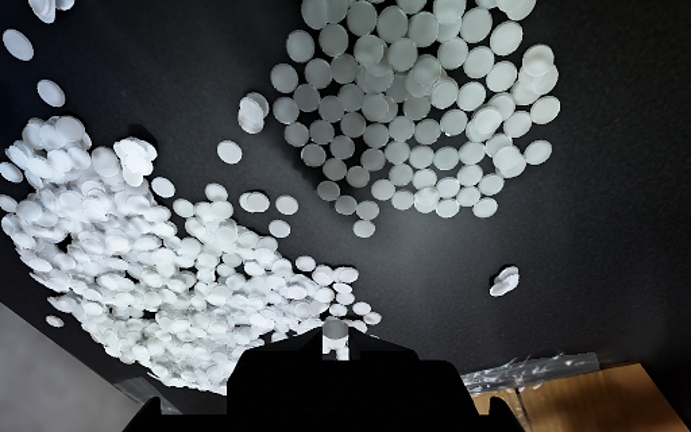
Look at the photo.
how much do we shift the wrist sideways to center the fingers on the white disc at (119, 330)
20.3 cm to the left, roughly.
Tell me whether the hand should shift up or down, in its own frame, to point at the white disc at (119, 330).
Move down.
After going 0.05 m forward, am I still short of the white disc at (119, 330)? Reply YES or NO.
YES
